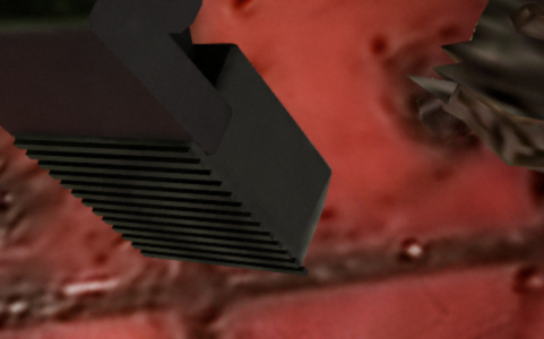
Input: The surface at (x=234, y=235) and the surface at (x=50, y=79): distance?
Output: About 0.8 inches, straight-line.
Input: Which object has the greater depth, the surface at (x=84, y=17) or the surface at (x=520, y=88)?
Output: The surface at (x=520, y=88).
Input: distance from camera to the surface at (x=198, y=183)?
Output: Roughly 3.0 inches.
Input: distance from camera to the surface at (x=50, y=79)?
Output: Its depth is about 2.8 inches.
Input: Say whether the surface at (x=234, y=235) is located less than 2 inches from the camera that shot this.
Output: no
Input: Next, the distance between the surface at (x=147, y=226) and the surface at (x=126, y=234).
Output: Estimated: 0.2 inches.
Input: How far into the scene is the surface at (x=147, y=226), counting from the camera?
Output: Somewhere near 3.4 inches.
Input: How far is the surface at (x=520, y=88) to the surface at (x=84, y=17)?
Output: ~3.2 inches
